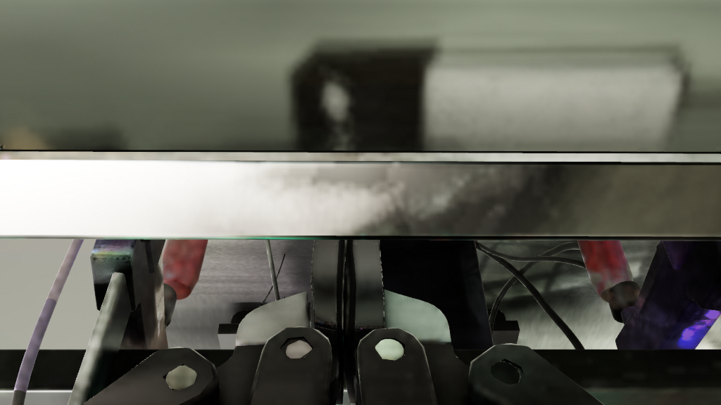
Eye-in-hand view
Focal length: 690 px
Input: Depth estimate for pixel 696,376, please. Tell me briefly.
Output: Somewhere near 24.3 cm.
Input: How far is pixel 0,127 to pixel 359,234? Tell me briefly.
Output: Close to 6.0 cm.
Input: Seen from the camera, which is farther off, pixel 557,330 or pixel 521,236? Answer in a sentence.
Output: The more distant is pixel 557,330.
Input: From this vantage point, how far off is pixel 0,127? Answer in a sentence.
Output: It's 11.1 cm away.
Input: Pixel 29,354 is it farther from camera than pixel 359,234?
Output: Yes
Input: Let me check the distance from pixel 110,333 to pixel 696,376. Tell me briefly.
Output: Around 20.3 cm.
